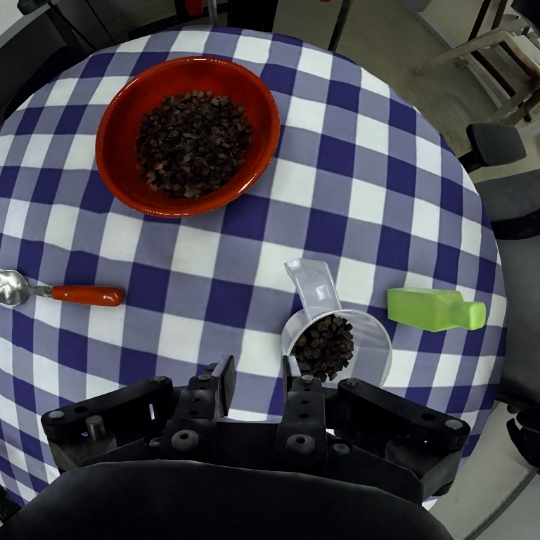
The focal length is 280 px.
[INFO] distance from fingertips to the green bottle: 150 millimeters
[INFO] the red bowl at pixel column 200, row 72 depth along approach from fingertips: 63 millimeters
[INFO] the red handled utensil depth (from camera): 229 millimeters
[INFO] point column 100, row 164 L/R of the fingertips: left
[INFO] point column 1, row 163 distance from fingertips: 415 millimeters
[INFO] the red bowl at pixel column 200, row 72 alignment move from the gripper's centerline: left 62 millimeters, then up 253 millimeters
